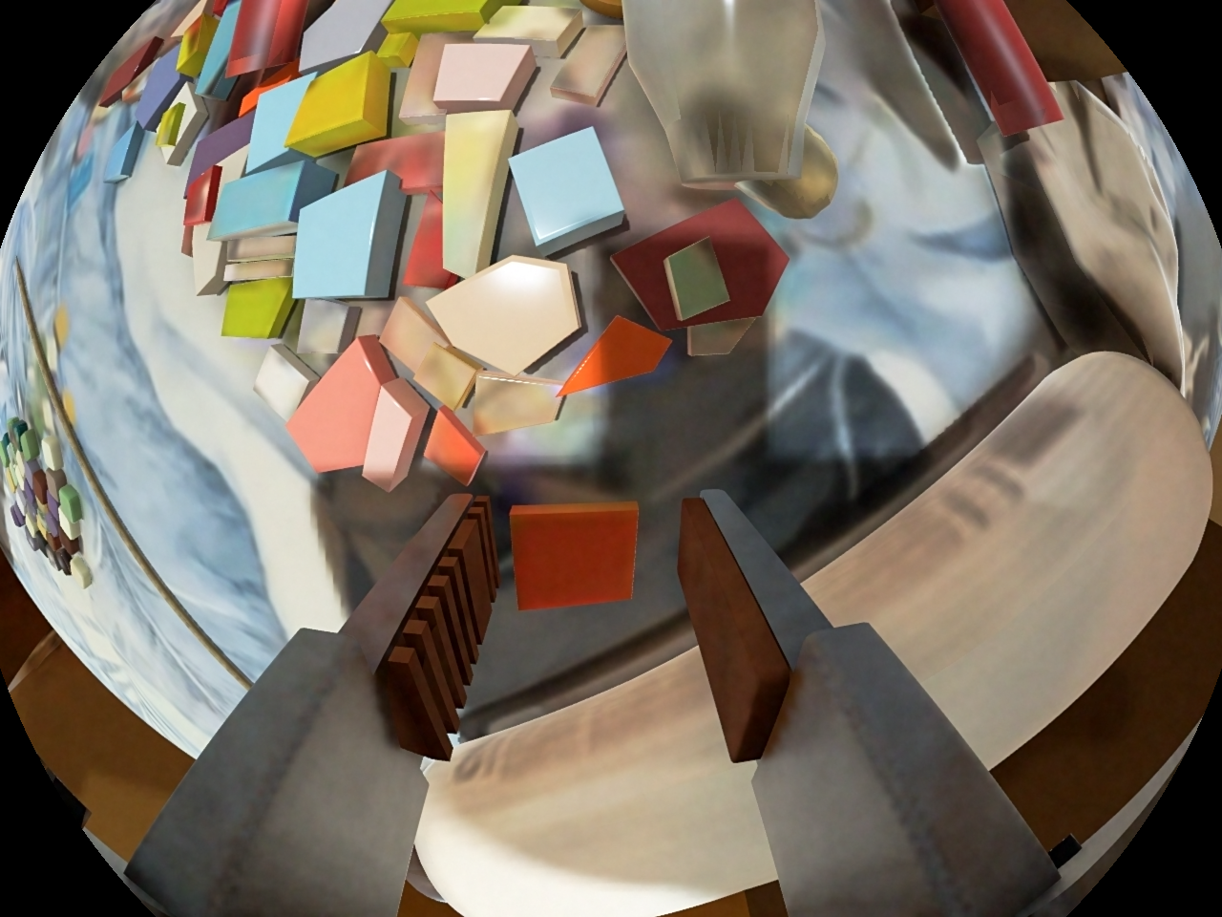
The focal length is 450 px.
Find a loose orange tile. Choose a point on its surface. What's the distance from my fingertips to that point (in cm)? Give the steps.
Where the fingertips would meet: pixel (587, 538), depth ≈ 7.1 cm
Loose orange tile: pixel (573, 569), depth ≈ 7.9 cm
Forward = object depth − fingertip depth = 7.9 − 7.1 = 0.8 cm
Right of the fingertips ≈ -0.3 cm
Down from the fingertips ≈ 0.7 cm
Distance = √(forward² + right² + down²) = √(0.8² + (-0.3)² + 0.7²) = 1.1 cm
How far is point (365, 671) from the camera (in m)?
0.030
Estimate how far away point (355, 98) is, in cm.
4.6
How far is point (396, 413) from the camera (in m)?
0.063
